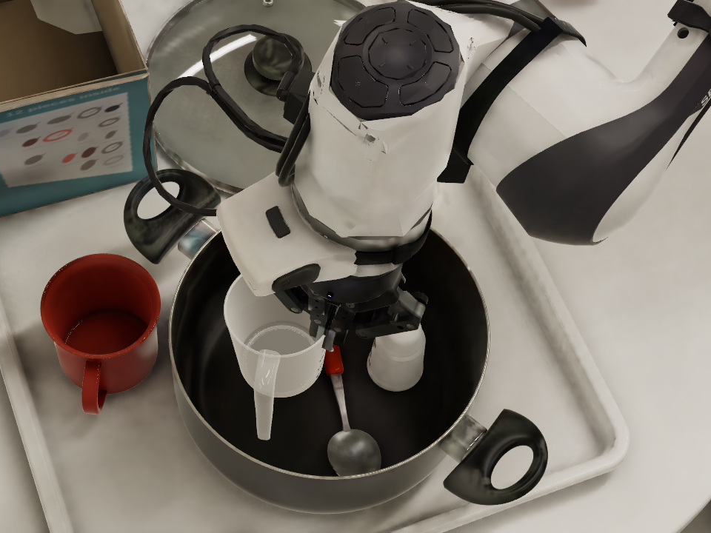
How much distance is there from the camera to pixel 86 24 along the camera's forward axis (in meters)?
1.371

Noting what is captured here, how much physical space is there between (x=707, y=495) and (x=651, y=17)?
488mm

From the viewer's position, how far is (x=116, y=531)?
1135mm

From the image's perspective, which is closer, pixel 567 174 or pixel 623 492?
pixel 567 174

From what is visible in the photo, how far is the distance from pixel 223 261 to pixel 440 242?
0.176 m

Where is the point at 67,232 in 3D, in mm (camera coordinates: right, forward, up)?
(-245, 1260, 29)

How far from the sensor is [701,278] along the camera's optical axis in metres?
1.287

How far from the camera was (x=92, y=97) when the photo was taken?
1.161 metres

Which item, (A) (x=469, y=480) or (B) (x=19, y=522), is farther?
(B) (x=19, y=522)

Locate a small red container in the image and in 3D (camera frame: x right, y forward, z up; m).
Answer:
(104,293), at (-0.203, 1.201, -0.022)

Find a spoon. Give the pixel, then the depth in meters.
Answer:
(351, 457), 1.168 meters

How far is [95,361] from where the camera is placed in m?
1.130

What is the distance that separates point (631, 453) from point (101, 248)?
47.3 cm

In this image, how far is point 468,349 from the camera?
1.197 meters

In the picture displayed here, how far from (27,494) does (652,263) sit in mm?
562

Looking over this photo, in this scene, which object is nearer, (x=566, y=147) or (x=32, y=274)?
(x=566, y=147)

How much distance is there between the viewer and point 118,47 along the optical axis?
1282mm

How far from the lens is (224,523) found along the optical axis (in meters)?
1.143

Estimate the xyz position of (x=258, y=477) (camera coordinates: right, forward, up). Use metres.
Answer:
(-0.071, 1.081, -0.154)
